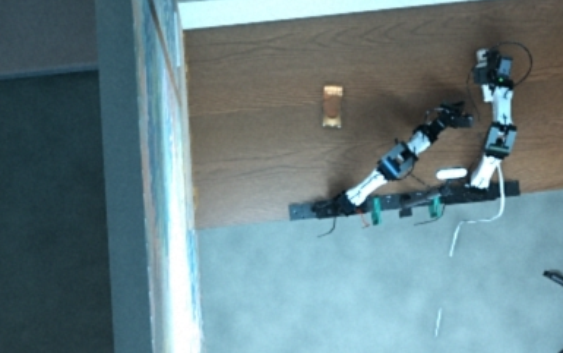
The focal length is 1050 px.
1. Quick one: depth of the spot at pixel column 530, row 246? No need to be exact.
4.9 metres.
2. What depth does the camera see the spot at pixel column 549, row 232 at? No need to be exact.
4.9 metres.
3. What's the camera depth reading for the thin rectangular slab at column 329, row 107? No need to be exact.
4.1 metres.
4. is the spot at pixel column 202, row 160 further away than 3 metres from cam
Yes.
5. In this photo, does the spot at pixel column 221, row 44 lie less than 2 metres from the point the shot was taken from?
No.
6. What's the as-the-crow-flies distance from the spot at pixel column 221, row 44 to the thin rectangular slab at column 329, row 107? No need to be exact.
0.5 metres.
